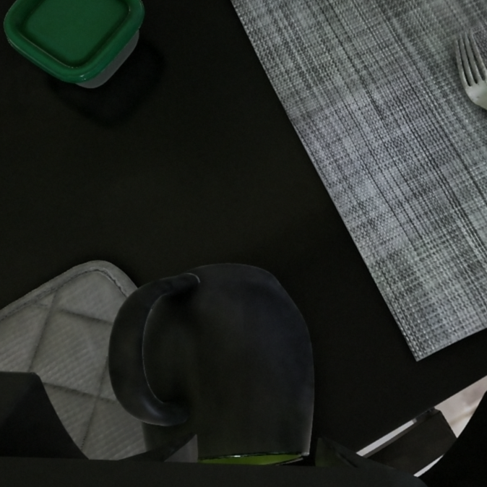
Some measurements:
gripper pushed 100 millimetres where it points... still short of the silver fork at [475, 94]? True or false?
true
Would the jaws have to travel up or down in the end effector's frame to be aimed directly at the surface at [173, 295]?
down
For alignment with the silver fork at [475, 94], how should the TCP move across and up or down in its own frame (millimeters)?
right: 166 and up: 70
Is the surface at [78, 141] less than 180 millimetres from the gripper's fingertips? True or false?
false
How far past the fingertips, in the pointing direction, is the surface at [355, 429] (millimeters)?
118
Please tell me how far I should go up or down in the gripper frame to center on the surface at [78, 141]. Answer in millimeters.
up: 36
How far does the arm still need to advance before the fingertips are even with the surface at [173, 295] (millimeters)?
110
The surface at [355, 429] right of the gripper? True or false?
true
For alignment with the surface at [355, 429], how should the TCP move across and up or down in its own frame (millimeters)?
right: 64 and down: 128
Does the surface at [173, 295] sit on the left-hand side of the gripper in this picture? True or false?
true
